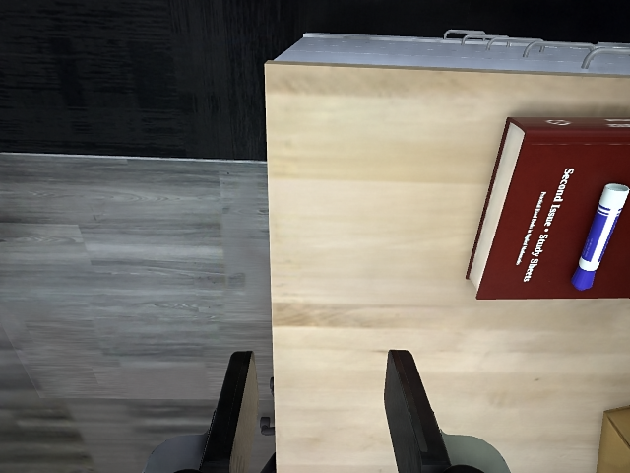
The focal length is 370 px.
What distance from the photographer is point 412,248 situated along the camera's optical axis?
0.435 meters

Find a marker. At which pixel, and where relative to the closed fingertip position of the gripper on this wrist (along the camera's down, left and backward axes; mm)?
[598,237], offset (-40, -279, -253)

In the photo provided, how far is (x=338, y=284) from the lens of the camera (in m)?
0.460

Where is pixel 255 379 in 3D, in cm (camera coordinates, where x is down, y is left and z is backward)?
(4.3, 1.8, -11.1)

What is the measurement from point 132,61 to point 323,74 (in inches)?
40.74

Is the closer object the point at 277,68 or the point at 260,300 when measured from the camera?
the point at 277,68

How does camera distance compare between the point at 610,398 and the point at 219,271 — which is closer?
the point at 610,398

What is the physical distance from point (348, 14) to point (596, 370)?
3.398 ft

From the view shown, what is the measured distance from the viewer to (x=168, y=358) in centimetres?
177.1

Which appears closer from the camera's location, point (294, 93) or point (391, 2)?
point (294, 93)

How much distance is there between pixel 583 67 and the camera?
420 mm

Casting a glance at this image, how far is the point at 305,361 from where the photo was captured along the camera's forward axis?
530 mm

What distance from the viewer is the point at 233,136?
123.7 centimetres

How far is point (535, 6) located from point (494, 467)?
4.441ft

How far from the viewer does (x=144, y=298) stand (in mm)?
1582

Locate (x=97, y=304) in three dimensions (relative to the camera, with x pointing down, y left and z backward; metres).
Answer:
(0.297, 0.941, -1.597)

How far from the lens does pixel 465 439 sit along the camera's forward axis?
82mm

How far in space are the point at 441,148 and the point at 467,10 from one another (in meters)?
0.942
